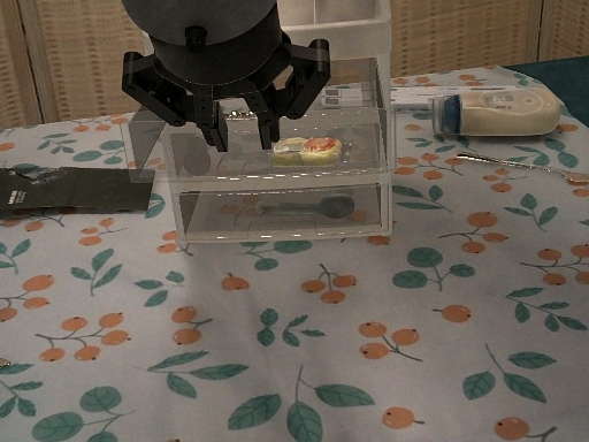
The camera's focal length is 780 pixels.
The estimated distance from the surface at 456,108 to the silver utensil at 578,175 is 171mm.
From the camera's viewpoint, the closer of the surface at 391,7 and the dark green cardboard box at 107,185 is the dark green cardboard box at 107,185.
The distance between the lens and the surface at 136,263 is 765mm.
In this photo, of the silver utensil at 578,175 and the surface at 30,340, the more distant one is the silver utensil at 578,175.
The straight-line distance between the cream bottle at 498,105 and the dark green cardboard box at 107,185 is 475mm.
